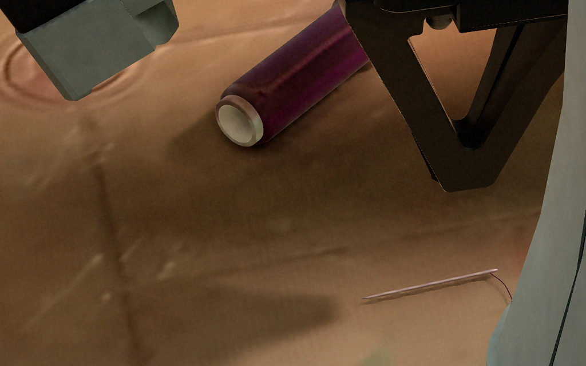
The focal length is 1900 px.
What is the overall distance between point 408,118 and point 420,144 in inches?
0.40

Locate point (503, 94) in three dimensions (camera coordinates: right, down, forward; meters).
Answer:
(0.051, -0.022, 0.462)

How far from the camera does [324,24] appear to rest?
1.875ft

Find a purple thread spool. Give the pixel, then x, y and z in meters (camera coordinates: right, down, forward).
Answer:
(315, 75), at (0.007, -0.032, 0.560)

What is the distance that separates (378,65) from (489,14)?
0.165 ft

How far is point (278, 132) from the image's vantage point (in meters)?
0.558

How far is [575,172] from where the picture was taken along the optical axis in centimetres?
20.4

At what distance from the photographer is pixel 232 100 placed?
0.548 m

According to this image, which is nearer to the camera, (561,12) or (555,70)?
(561,12)

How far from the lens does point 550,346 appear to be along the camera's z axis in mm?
212

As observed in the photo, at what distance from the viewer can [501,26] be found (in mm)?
394

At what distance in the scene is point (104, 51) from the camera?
1.383 feet

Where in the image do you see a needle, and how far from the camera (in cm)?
[484,273], 50.8 cm

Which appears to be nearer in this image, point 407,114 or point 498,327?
point 498,327

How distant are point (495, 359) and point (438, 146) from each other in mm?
234

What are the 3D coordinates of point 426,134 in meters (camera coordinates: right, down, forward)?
(0.033, -0.012, 0.462)

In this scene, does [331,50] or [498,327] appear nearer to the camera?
[498,327]

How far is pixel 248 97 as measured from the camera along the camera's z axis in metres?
0.548

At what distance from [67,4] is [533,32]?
0.113m
